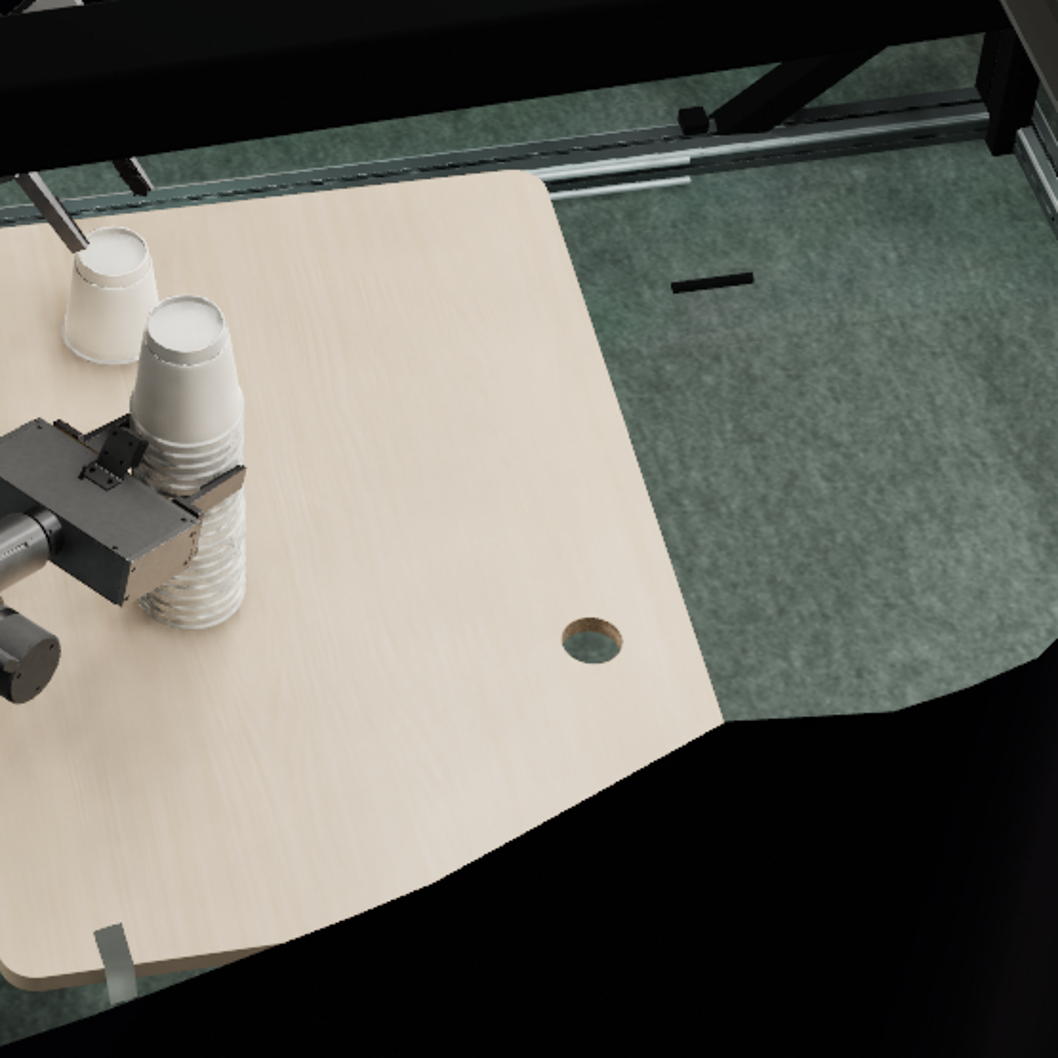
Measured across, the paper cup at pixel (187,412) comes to 0.07 metres.
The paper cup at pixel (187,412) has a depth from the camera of 3.12 metres.
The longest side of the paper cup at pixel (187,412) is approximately 0.12 metres.
